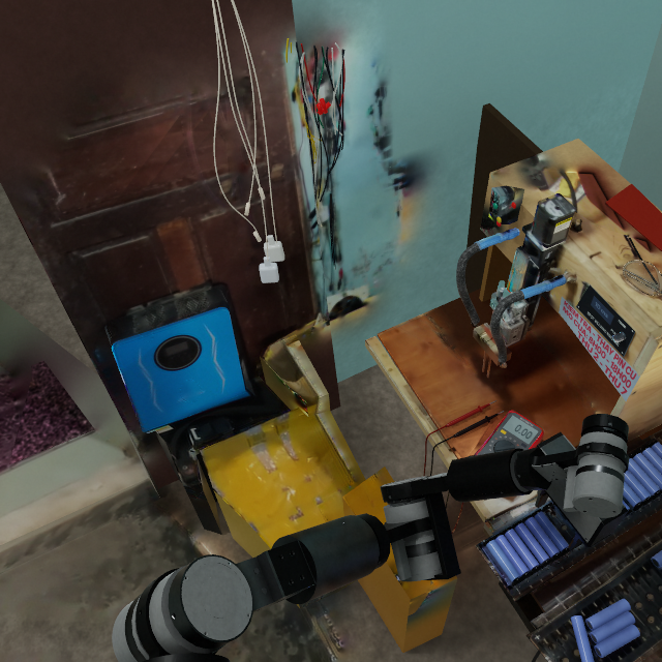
Query: Would you mind estimating how wide the blue inverter is? Reply in plain English.
Result: The real width of the blue inverter is about 0.28 metres.
Query: Report the point-to-point distance between the spot welder control panel located at (603, 321) and the purple floor mat located at (47, 404). Reply in plain English.
Result: Taking depth into account, the spot welder control panel located at (603, 321) and the purple floor mat located at (47, 404) are 1.64 metres apart.
Query: How do the spot welder control panel located at (603, 321) and the blue inverter compare, which is closer to the camera? Reply in plain English.
Result: The nearer to the camera, of the spot welder control panel located at (603, 321) and the blue inverter, is the spot welder control panel.
Query: Looking at this photo, what's the depth of the purple floor mat? Reply in plain English.
Result: The purple floor mat appears at a camera distance of 2.13 metres.
